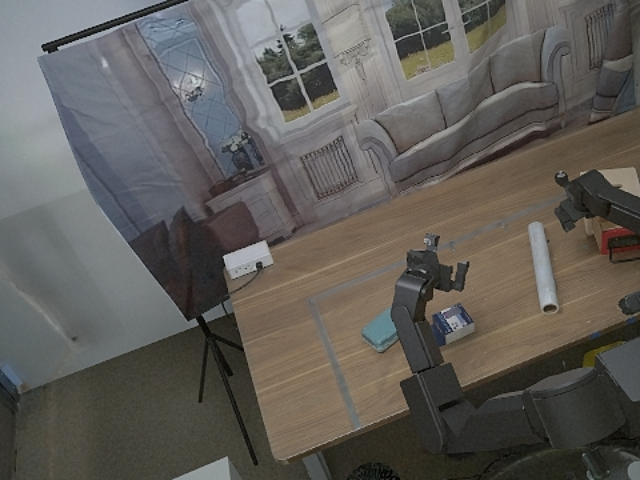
Given the long whitish cylinder at pixel (546, 282) and the white power outlet box at pixel (242, 263), the farther one from the lens is the white power outlet box.
The distance separating pixel (486, 414) and the white power outlet box at pixel (242, 263) is roughly 1.0 m.
The estimated depth of pixel (559, 160) from the camera is 2.3 m.
Measured in 3D, the distance from the long whitish cylinder at pixel (546, 282) to pixel (136, 214) is 1.1 m.
From the viewpoint of this photo, pixel (136, 214) is 2.1 m away.
Straight-line distance, pixel (559, 160) to pixel (342, 272): 0.8 m.
